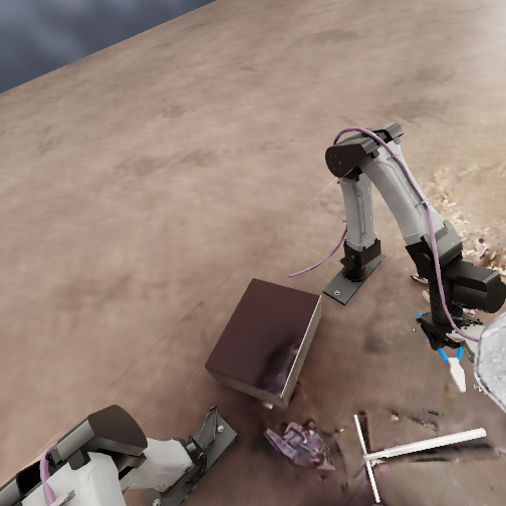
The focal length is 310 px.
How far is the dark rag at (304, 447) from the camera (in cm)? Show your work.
True size: about 15.0 cm
Endpoints: (266, 429), (332, 460)
Size in the image = sqrt((332 - 266)^2 + (460 - 429)^2) = 73 px
Depth = focal length * true size / size in the image = 310 * 15.0 / 73 = 63.7 cm
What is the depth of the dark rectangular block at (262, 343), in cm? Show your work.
True size: about 27.0 cm
Endpoints: (243, 392), (285, 286)
Size in the image = sqrt((285 - 243)^2 + (392 - 286)^2) = 114 px
Depth = focal length * true size / size in the image = 310 * 27.0 / 114 = 73.4 cm
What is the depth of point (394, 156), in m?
0.538
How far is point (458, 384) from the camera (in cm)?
65.2
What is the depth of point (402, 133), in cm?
55.2
